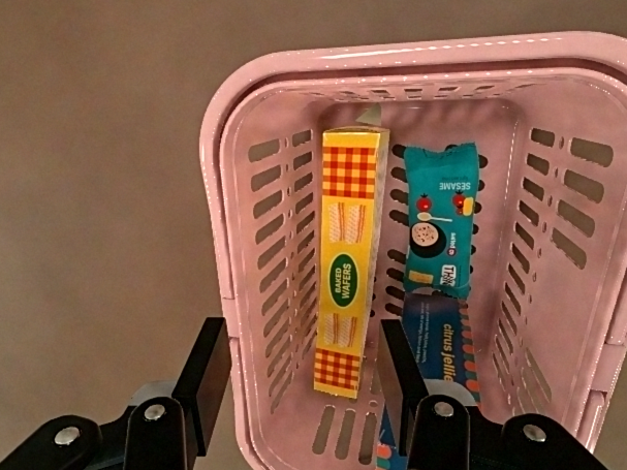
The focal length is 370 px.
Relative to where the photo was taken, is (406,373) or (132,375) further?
(132,375)

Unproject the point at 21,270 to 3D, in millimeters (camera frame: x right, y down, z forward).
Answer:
(-384, 46, 483)

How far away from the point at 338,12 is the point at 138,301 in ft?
1.236

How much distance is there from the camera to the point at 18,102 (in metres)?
0.393

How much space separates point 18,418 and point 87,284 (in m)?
0.356

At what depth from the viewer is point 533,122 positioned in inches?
9.91

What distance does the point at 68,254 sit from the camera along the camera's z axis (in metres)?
0.450

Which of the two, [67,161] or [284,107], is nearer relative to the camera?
[284,107]

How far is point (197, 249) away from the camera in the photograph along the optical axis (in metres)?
0.397

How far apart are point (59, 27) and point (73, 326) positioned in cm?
36.1

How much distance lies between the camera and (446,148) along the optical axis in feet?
0.977

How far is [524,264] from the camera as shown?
1.028 feet

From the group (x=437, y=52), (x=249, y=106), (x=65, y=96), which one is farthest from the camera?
(x=65, y=96)

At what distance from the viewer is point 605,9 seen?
244 millimetres

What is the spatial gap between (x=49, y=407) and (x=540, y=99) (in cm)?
74.1

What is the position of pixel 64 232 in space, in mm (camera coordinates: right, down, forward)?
(-298, -3, 440)

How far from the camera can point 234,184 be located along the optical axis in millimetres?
197
